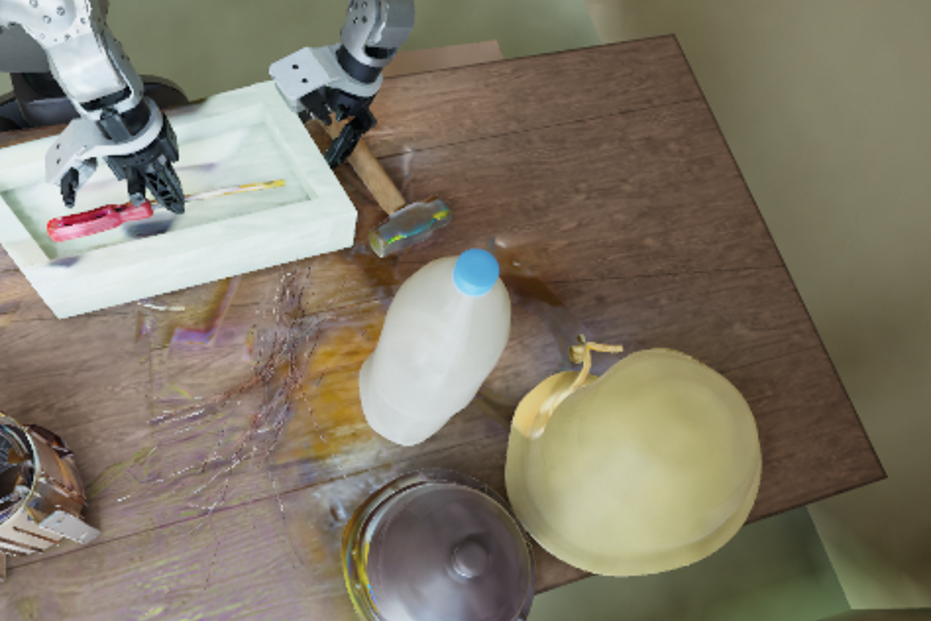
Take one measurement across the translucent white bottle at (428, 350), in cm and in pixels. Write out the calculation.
Physical size ≈ 9.4 cm
Edge pixels: (383, 327), (484, 378)
Size in pixels = sqrt((484 - 383)^2 + (378 - 327)^2) = 113 px
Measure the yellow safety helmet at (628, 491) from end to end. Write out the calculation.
Physical size ≈ 24.0 cm
Edge pixels: (615, 575), (652, 348)
Size in pixels = sqrt((652 - 615)^2 + (575 - 348)^2) = 230 px
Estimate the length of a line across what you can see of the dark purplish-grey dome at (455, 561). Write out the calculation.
Physical size ≈ 18.2 cm
Edge pixels: (357, 611), (524, 528)
Size in pixels = sqrt((524 - 357)^2 + (611 - 528)^2) = 186 px
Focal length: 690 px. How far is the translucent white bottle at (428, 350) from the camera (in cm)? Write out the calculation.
Distance from the camera = focal length * physical size / size in pixels = 690 * 9.4 / 113 = 57.4 cm
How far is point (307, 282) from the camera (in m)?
0.823
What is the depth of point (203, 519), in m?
0.724
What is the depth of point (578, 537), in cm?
71.5
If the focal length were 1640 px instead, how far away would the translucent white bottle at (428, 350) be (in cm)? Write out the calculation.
Distance from the camera = focal length * physical size / size in pixels = 1640 * 9.4 / 113 = 136.4 cm
